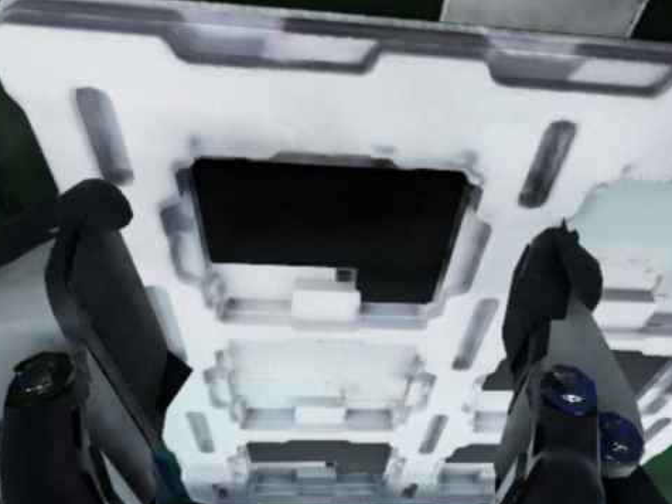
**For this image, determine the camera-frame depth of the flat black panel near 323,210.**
6.2 in.

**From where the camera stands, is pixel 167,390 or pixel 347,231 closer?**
Pixel 167,390.

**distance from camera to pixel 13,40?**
4.6 in.

